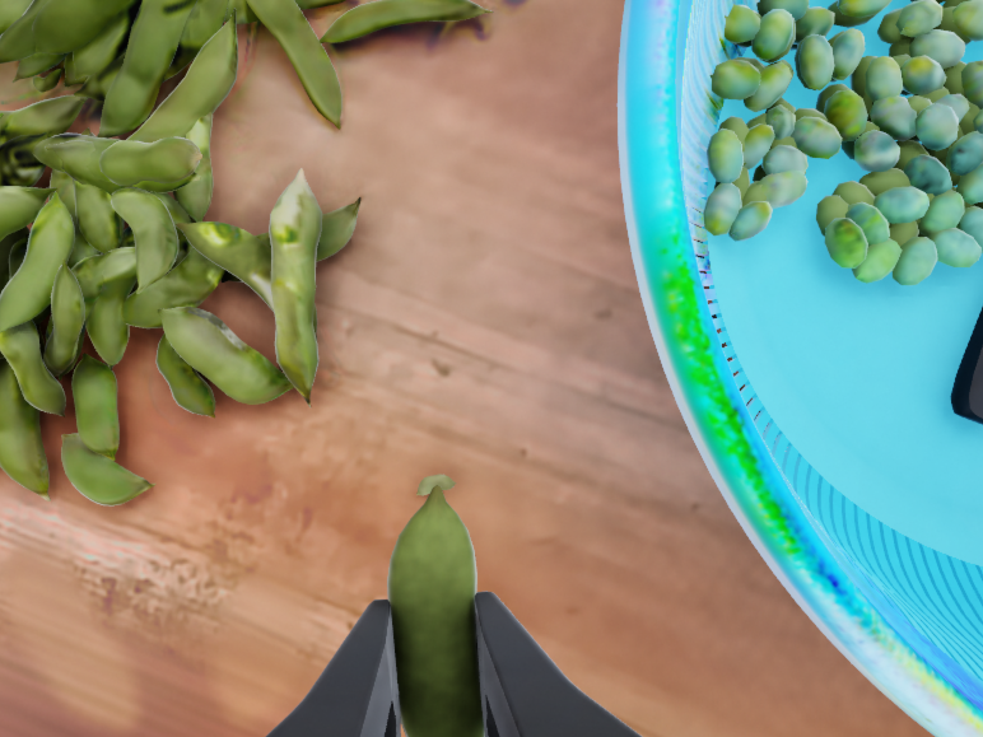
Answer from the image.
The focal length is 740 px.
Operator: The distance from the gripper fingertips to the green shelled beans at (975,110) is what?
1. 46.1 cm
2. 100.1 cm
3. 9.8 cm
4. 21.2 cm
Robot: 4
Operator: Looking through the gripper camera, what's the vertical distance between the gripper's aim line and the long pod at (296,335)?
Robot: Up: 1.4 cm
Operator: Find the offset of the small pod at (224,242) from the fingertip point, expressed in the gripper frame.
1. right: 5.3 cm; down: 3.6 cm; forward: 10.9 cm
2. left: 5.3 cm; up: 3.6 cm; forward: 10.9 cm
3. right: 5.3 cm; up: 3.6 cm; forward: 10.9 cm
4. left: 5.3 cm; down: 3.6 cm; forward: 10.9 cm
Robot: 2
Operator: Teleop check — nudging the hand 15 cm forward, would it still be short of the long pod at (296,335)?
1. No
2. Yes
Robot: 1
Operator: Does the end effector have to travel left to line up with the long pod at (296,335)?
1. No
2. Yes
Robot: 2
